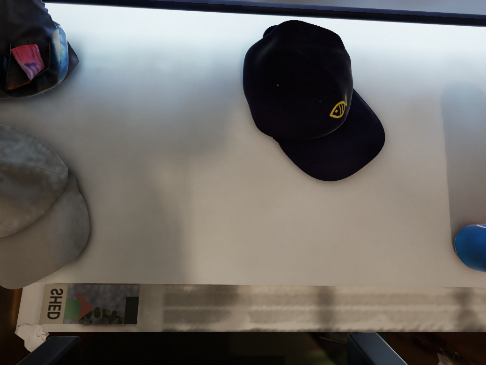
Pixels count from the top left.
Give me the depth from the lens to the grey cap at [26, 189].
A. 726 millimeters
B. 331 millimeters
B. 331 millimeters
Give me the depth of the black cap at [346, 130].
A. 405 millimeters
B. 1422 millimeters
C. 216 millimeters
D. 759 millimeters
A. 405 millimeters
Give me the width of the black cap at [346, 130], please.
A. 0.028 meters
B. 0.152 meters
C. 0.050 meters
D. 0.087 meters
B. 0.152 meters
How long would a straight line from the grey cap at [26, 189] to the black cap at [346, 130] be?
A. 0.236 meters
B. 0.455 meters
B. 0.455 meters
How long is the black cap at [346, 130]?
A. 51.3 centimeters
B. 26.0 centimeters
B. 26.0 centimeters
